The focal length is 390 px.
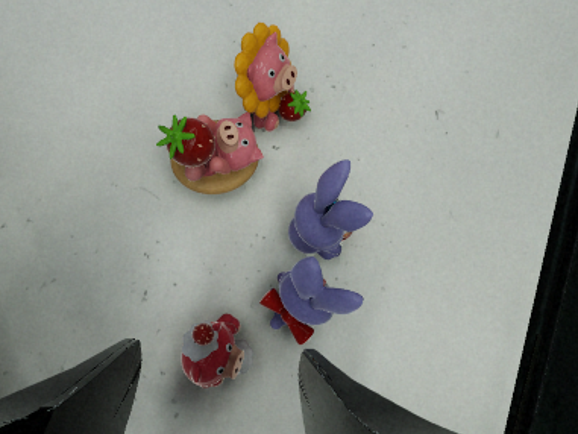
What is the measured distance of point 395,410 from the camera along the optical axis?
8.6 centimetres

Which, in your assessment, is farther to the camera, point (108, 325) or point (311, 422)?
point (108, 325)

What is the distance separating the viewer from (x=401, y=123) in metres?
0.323

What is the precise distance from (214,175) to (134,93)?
0.094m

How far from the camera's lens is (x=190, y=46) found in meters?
0.308

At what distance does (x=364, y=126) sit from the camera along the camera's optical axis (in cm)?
31.7

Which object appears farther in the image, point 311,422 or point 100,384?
point 311,422

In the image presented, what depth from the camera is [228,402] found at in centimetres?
24.2

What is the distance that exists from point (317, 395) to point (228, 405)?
157mm

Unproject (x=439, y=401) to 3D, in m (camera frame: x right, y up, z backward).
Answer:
(0.101, -0.128, -0.270)

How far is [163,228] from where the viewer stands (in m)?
0.266

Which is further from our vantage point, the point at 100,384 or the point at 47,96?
the point at 47,96

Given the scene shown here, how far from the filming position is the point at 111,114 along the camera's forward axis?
281 millimetres

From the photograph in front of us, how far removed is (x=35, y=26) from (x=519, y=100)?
0.385 m

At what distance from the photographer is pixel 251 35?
0.252 meters

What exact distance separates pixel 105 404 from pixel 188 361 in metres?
0.108

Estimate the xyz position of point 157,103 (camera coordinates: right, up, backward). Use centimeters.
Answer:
(-10.2, 8.4, -29.0)

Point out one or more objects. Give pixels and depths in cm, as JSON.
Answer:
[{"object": "purple rabbit toy", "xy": [302, 295], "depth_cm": 21.0}, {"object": "pink animal toy", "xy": [219, 155], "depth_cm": 26.1}]
